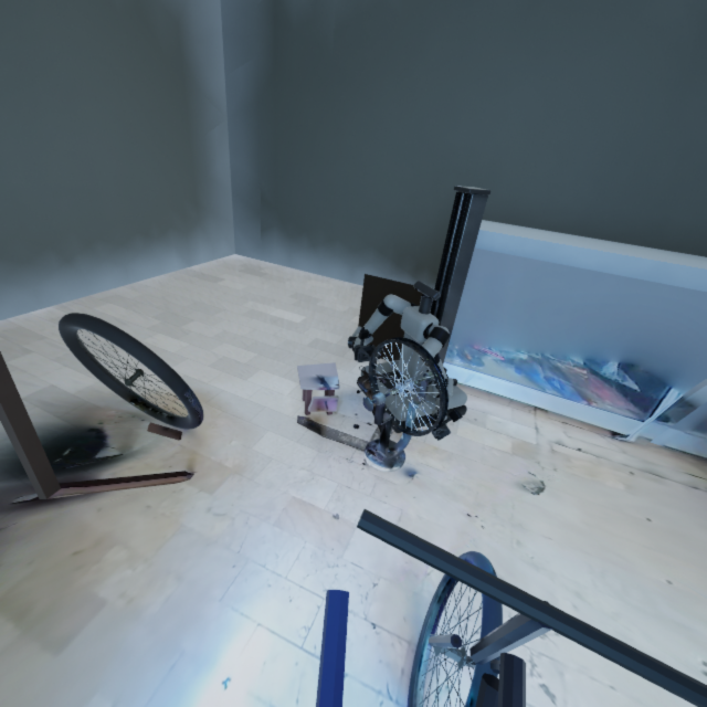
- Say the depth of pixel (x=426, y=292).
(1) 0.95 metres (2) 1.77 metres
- 2
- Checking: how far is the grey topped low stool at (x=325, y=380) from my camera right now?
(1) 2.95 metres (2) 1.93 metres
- 2
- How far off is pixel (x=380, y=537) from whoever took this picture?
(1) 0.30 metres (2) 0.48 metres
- 2
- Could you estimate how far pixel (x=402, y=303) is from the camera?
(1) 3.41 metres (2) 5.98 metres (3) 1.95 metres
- 3
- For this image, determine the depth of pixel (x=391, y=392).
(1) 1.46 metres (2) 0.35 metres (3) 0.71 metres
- 1
